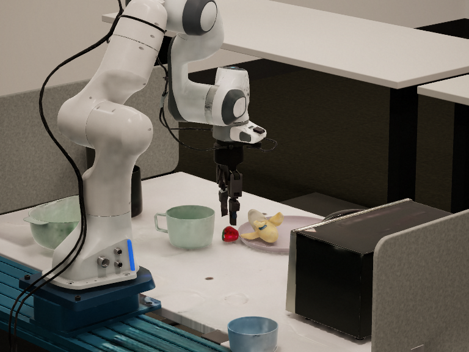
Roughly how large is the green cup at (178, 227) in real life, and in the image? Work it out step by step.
Physical size ≈ 15.5 cm
Edge pixels: (155, 227), (214, 227)
Size in the image = 214 − 155 = 59 px
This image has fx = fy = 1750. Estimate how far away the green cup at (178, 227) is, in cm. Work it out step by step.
Depth = focal length × physical size / size in the image = 1750 × 15.5 / 59 = 459.7 cm
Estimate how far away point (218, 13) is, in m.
4.076
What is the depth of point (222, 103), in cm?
424.3
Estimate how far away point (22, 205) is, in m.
4.754
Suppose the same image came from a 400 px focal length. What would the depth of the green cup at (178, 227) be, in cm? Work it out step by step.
Depth = focal length × physical size / size in the image = 400 × 15.5 / 59 = 105.1 cm
